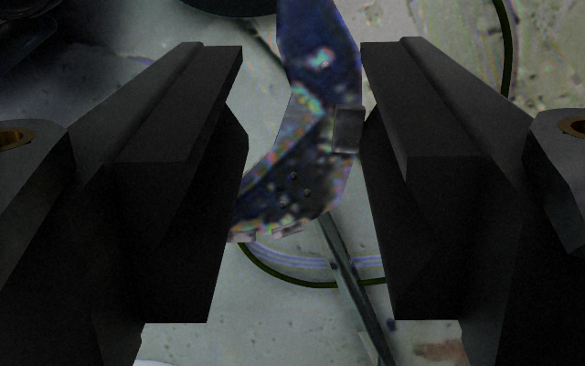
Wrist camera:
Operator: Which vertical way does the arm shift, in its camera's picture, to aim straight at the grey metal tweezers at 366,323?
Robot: Down
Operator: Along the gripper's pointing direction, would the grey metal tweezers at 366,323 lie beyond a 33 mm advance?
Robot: Yes
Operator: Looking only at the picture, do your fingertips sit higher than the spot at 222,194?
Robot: Yes
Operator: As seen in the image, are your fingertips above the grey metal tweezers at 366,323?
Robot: Yes
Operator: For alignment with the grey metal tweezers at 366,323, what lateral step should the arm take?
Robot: Right 28 mm
